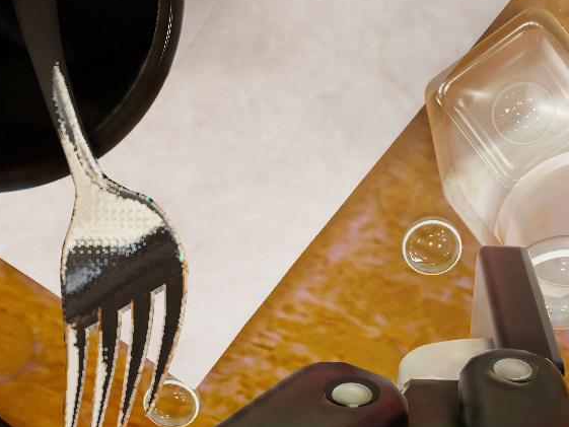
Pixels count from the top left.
| more distant of point (143, 82) / the single glass gem at (428, 236) | the single glass gem at (428, 236) |
| d(the bottle at (554, 174), point (141, 174)) | 115 mm |
| the fork at (98, 269) → the single glass gem at (428, 236) length | 133 mm |
| the fork at (98, 269) z-depth | 214 mm |
| deeper object, point (174, 28) vs point (67, 10) | point (67, 10) |
